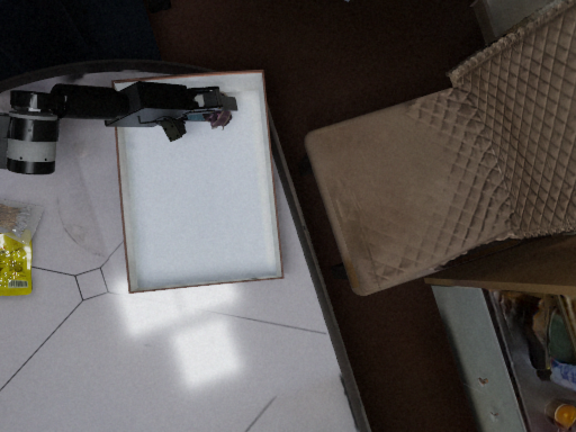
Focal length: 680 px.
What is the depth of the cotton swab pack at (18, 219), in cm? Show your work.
Physical size ≈ 6.2 cm
Endpoints: (15, 239), (22, 203)
Size in the image = √((22 − 15)² + (239 − 203)²) = 37 px
Distance from the camera = focal length × physical size ÷ size in the image = 680 × 6.2 ÷ 37 = 113.9 cm
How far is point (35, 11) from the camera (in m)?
1.200
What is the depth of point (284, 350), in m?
1.197
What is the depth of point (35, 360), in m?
1.153
